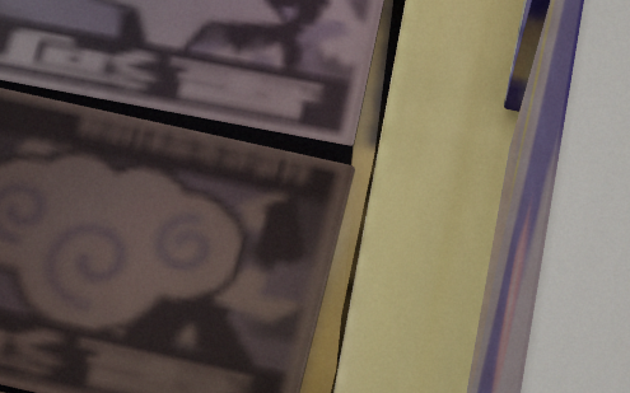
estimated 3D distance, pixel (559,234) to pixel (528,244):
3 cm
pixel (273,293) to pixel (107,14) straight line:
10 cm
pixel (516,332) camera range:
29 cm
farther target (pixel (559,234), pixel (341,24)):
Pixel (341,24)
